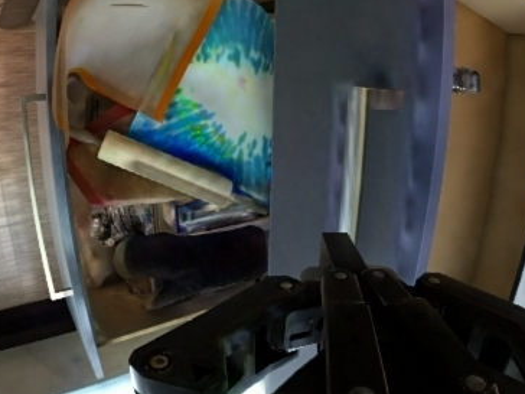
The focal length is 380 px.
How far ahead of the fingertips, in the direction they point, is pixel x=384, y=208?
7.3 cm ahead.
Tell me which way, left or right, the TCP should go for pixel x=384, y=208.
Should be right.
